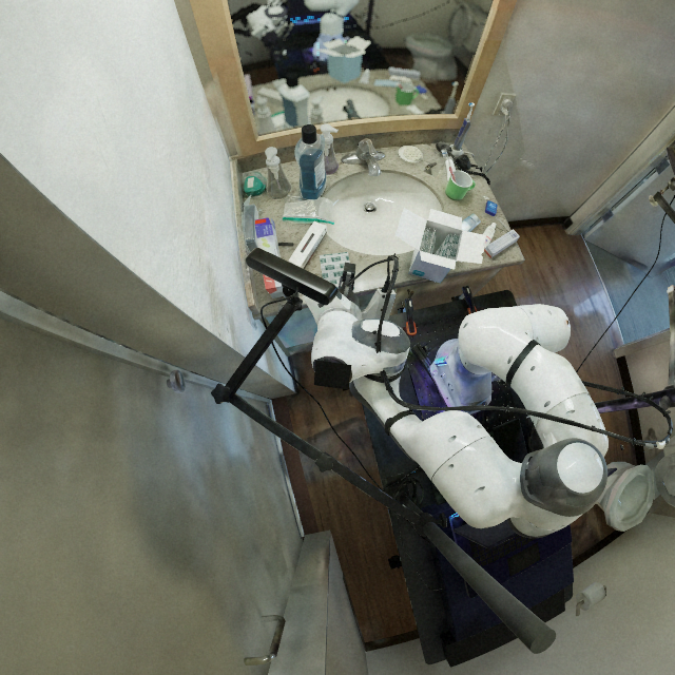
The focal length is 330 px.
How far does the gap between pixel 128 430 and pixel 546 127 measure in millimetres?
1742

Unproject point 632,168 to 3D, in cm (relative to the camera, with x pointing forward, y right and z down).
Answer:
(122.8, 173.4, -99.6)

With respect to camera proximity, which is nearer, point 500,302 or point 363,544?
point 500,302

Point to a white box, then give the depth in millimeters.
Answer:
(473, 242), 809 millimeters

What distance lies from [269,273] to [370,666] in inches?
76.21

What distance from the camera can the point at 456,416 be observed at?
0.451 metres

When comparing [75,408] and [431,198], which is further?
[431,198]

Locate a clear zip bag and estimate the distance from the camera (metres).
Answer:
[319, 212], 1.006 metres

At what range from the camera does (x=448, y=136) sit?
1070 mm

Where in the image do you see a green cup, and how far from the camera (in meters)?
(450, 189), 0.990 meters

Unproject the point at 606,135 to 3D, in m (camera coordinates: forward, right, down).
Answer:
(1.071, 1.366, -1.024)

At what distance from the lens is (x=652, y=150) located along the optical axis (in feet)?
3.385

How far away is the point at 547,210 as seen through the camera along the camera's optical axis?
1.815m

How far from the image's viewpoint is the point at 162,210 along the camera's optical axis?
375mm

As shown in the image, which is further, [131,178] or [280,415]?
[280,415]

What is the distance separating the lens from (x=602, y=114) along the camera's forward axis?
3.053 feet

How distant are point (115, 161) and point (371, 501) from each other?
1731mm

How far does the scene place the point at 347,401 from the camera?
5.613 feet

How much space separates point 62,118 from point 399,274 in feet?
2.945

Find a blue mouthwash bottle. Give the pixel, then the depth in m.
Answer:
(312, 162), 0.843 m

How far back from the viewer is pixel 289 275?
21.21 inches
